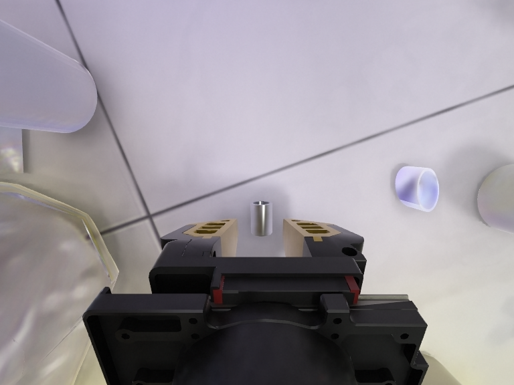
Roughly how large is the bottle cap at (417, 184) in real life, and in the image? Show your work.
Actual size ≈ 3.0 cm
Endpoints: (415, 208), (419, 167)
Apparent size = √((419 − 415)² + (208 − 167)²) = 41 px
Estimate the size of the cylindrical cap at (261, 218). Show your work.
Actual size ≈ 2.7 cm
Endpoints: (261, 201), (261, 236)
Apparent size = 236 − 201 = 35 px
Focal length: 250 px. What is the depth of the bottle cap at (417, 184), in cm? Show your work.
Distance from the camera = focal length × actual size ÷ apparent size = 250 × 3.0 ÷ 41 = 18.3 cm
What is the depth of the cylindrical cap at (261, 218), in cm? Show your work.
Distance from the camera = focal length × actual size ÷ apparent size = 250 × 2.7 ÷ 35 = 19.3 cm
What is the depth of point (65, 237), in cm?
15.0
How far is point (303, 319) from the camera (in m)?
0.072
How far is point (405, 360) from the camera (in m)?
0.082
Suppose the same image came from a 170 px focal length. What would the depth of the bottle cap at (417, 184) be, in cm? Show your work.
Distance from the camera = focal length × actual size ÷ apparent size = 170 × 3.0 ÷ 41 = 12.4 cm
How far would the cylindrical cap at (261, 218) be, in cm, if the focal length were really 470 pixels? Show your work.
Distance from the camera = focal length × actual size ÷ apparent size = 470 × 2.7 ÷ 35 = 36.3 cm
